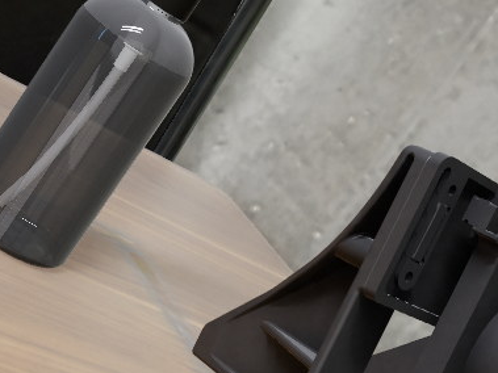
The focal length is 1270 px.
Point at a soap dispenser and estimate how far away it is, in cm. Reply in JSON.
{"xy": [118, 51], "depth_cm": 63.7}
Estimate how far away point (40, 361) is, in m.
0.575
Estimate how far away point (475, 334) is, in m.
0.396
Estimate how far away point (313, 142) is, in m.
1.089
